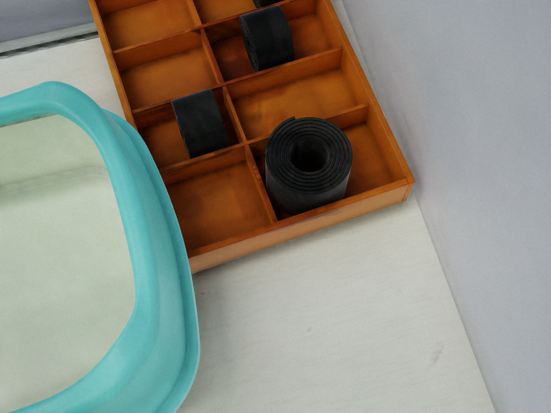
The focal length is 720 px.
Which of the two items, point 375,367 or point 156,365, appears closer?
point 156,365

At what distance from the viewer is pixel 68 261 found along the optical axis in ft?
2.42

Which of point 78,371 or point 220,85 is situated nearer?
point 78,371

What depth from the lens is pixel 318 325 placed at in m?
0.71

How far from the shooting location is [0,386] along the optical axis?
2.263ft

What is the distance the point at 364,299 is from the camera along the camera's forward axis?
725mm

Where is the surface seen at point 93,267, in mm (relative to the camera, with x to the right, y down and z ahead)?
(-186, 62, 734)

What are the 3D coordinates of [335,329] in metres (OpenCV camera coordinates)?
(0.060, 0.123, 0.714)

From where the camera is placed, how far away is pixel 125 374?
20.64 inches

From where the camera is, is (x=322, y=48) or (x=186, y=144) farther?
(x=322, y=48)

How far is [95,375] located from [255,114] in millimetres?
365

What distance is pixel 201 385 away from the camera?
0.69 meters

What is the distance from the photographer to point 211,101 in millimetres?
726

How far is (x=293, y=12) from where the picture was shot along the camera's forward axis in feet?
2.71

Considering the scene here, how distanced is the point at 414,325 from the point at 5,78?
52.8cm

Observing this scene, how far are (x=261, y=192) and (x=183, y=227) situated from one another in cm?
9.0

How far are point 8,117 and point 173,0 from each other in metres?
0.30
